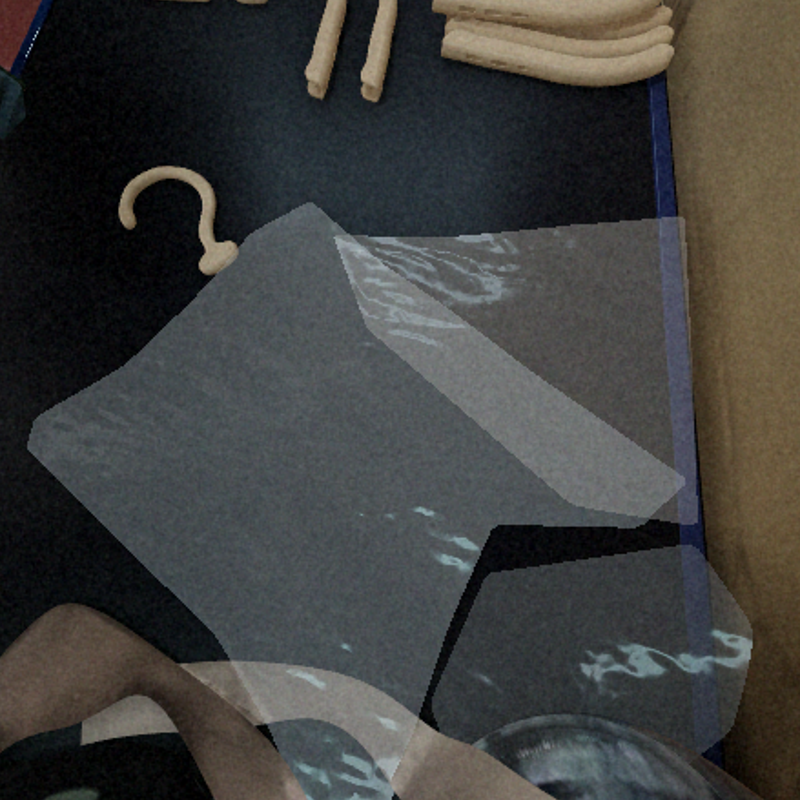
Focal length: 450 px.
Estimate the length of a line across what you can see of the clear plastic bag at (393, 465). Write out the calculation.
True span ≈ 28.3 cm
Endpoints: (207, 626), (683, 217)
Span in the image = √((683 - 207)² + (626 - 217)²) = 628 px
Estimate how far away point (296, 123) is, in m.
0.257
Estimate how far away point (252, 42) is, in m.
0.278
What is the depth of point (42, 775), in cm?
15.7
